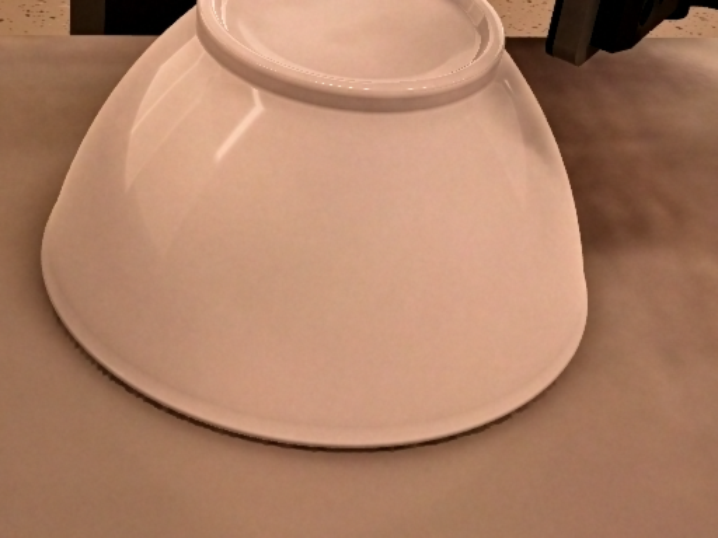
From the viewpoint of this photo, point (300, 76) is 27.1 centimetres away.
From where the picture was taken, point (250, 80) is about 27.6 centimetres away.
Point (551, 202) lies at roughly 30.1 centimetres from the camera.
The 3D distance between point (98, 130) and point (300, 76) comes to 5.7 centimetres.
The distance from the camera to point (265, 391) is 27.9 centimetres.
